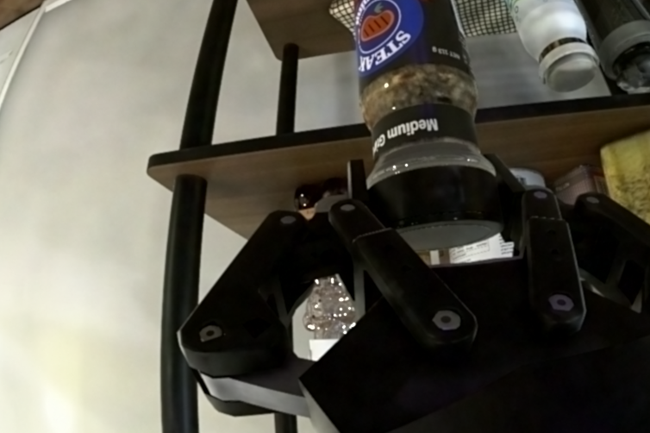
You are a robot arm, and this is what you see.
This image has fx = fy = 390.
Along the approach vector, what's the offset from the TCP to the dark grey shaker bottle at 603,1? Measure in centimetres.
approximately 27.2 centimetres
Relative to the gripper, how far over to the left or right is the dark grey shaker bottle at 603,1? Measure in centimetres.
27.7 centimetres right
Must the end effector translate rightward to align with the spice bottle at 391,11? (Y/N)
N
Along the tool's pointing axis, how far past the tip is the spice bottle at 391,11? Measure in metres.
approximately 0.018 metres
